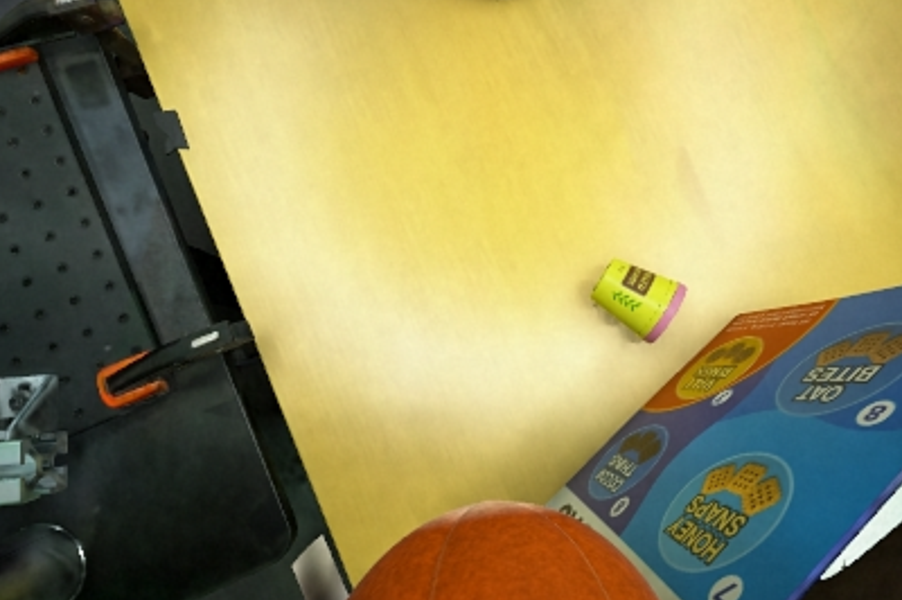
What's the minimum gripper opening that fits around the yellow play dough tub at (x=641, y=305)? A rough figure will do. Tell me briefly.
roughly 5 cm
From where this photo was taken, how far away is the yellow play dough tub at (x=641, y=305)? A rough figure will do. Answer in a sentence.
It's roughly 36 cm from the lens.
